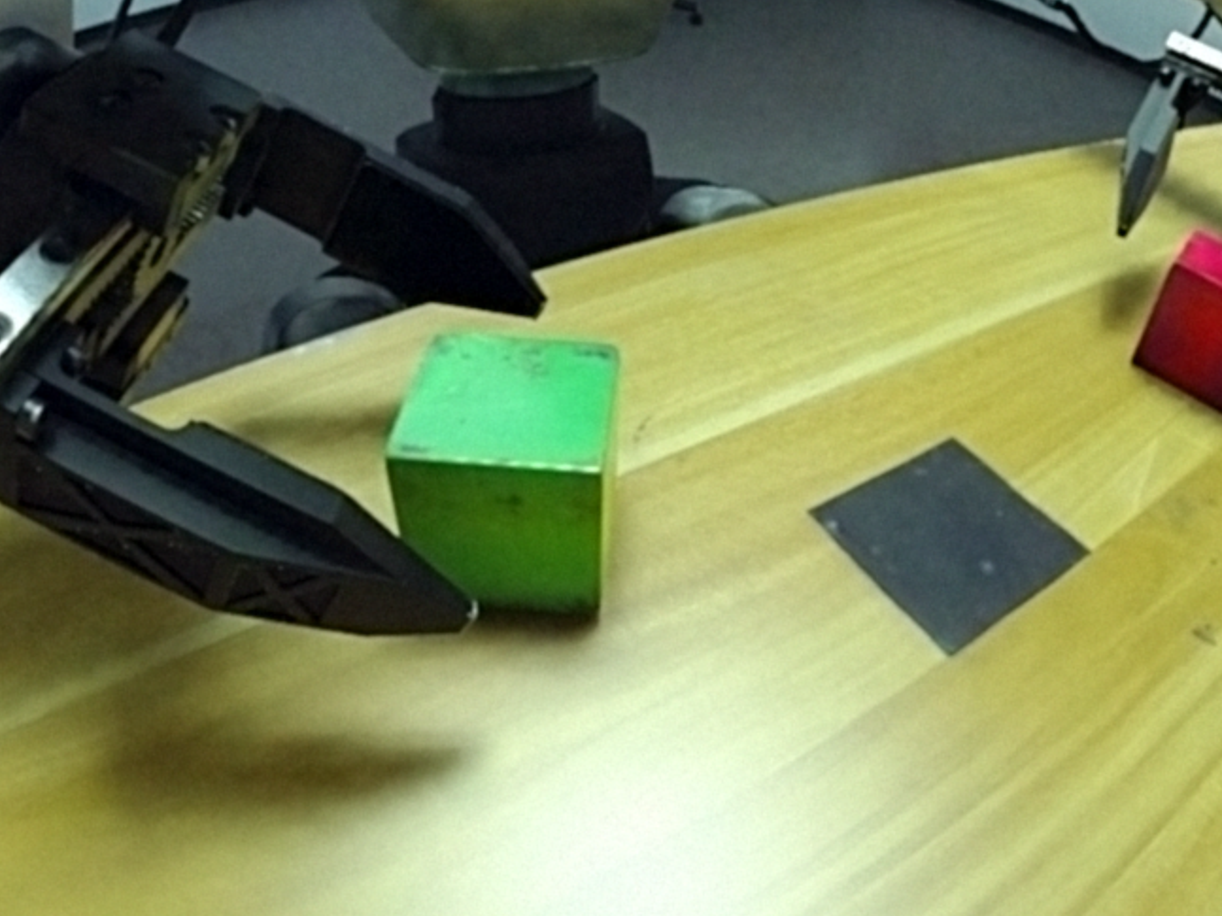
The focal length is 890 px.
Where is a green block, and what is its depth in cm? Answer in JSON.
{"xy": [492, 476], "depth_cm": 15.3}
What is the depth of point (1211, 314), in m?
0.230
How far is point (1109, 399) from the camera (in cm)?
24.4
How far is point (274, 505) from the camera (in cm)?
11.6
